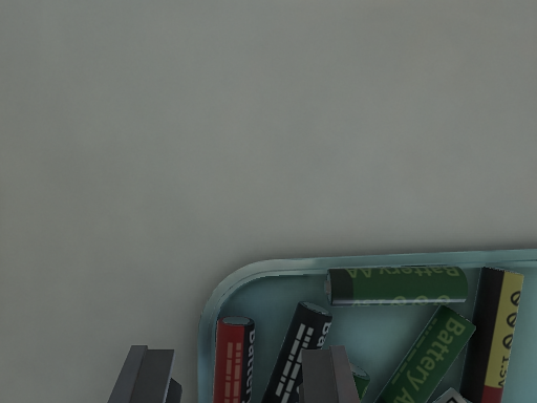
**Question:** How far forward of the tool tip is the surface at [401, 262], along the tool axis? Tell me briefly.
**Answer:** About 0.045 meters.

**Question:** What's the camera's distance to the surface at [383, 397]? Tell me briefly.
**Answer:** Around 0.148 meters.

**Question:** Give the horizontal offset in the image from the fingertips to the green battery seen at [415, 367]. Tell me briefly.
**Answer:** 0.061 meters right, roughly.

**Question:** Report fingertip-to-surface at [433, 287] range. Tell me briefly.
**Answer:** My estimate: 0.074 meters.

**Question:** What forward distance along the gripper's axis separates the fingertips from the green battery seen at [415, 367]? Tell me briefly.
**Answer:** About 0.018 meters, forward only.

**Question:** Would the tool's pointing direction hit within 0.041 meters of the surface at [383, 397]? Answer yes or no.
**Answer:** No

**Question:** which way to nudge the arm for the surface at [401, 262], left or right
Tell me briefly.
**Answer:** Confirmed: right.

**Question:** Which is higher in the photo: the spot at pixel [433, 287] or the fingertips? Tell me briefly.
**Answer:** In the photo, the spot at pixel [433, 287] appears higher than the fingertips.

